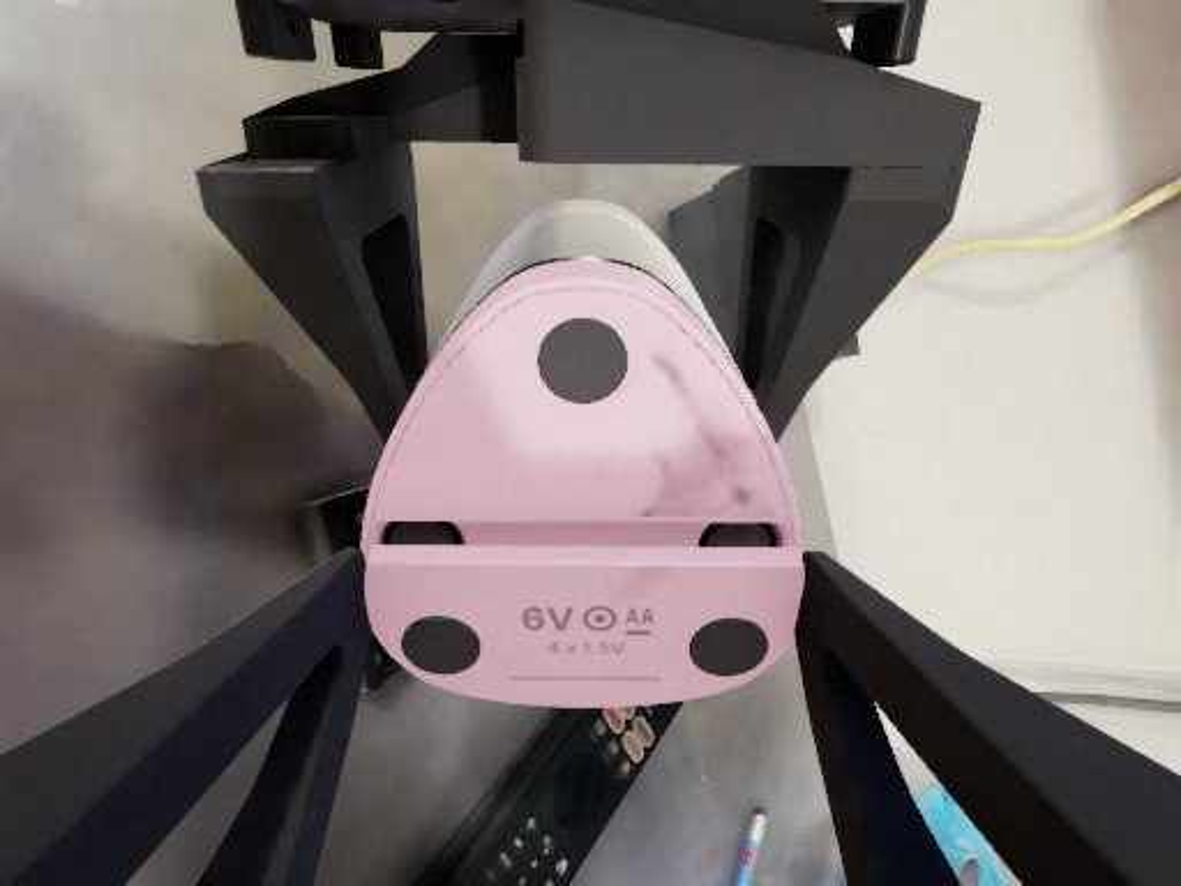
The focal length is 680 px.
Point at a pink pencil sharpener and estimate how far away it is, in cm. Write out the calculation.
Position in the image: (614, 398)
Edges: (403, 411), (756, 404)
Apparent span = √((756 − 403)² + (411 − 404)²) = 353 px
Physical span ≈ 5.4 cm
Distance = focal length × physical span / apparent span = 680 × 5.4 / 353 = 10.4 cm
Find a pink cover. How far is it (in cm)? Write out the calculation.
Position in the image: (510, 647)
Edges: (371, 625), (793, 628)
Apparent span = √((793 − 371)² + (628 − 625)²) = 422 px
Physical span ≈ 7.0 cm
Distance = focal length × physical span / apparent span = 680 × 7.0 / 422 = 11.3 cm
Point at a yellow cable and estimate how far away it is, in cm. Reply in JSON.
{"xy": [1126, 213], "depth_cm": 33.9}
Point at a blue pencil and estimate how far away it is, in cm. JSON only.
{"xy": [750, 854], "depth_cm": 37.0}
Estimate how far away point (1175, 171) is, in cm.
34.2
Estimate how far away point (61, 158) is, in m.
0.209
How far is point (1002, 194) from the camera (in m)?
0.396
